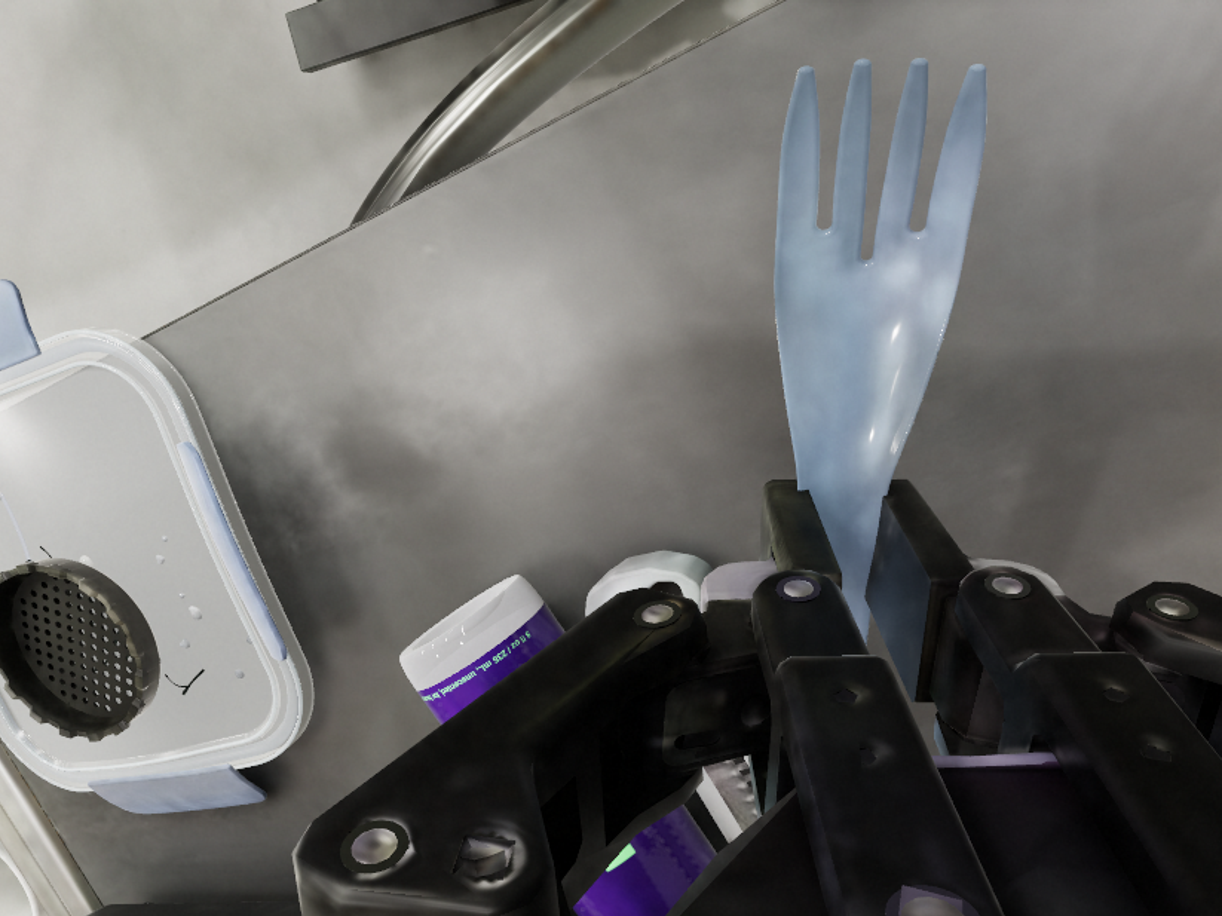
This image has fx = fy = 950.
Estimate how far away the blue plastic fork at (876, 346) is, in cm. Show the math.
True size ≈ 2.4 cm
Edges: (776, 330), (936, 356)
Size in the image = √((936 − 776)² + (356 − 330)²) = 162 px
Distance = focal length × true size ÷ size in the image = 950 × 2.4 ÷ 162 = 14.1 cm
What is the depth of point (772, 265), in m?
0.245
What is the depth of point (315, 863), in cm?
8.2
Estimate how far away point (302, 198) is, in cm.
124.5
